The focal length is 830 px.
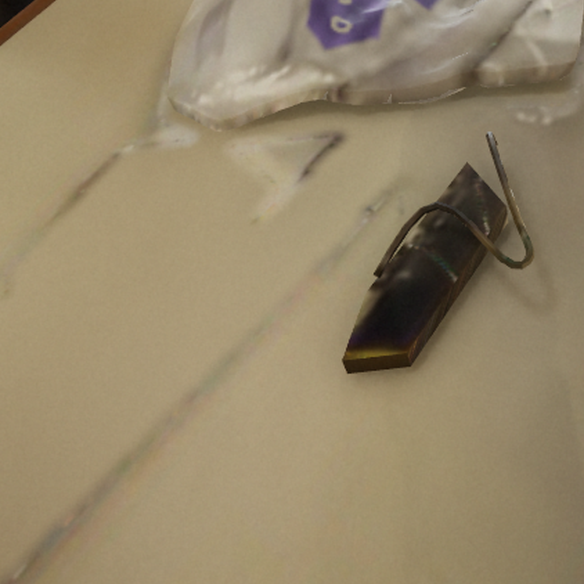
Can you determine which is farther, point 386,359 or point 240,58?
point 240,58

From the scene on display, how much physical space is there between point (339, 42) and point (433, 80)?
28 millimetres

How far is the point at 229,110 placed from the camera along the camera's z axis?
212 mm

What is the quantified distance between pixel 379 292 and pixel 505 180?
33mm

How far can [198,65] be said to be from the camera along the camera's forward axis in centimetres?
22.4

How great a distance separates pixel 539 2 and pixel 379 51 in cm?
4.0

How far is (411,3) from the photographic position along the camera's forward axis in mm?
216

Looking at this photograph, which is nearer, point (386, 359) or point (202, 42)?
point (386, 359)

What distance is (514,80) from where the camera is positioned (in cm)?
19.2

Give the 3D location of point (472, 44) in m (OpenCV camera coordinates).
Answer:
(0.043, -0.059, 0.200)

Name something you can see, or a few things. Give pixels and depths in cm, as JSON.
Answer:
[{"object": "black binder clip", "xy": [418, 302], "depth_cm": 15.9}, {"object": "white purple tissue pack", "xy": [335, 3], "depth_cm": 21.8}]

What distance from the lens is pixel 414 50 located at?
0.675 feet

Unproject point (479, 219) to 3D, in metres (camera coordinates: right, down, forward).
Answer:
(0.038, -0.015, 0.168)

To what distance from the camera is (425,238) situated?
168 millimetres

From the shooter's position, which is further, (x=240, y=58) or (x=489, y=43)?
(x=240, y=58)

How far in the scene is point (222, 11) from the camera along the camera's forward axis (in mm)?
229

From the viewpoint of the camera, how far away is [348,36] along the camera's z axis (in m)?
0.211

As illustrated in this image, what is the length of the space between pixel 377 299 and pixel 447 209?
22 millimetres
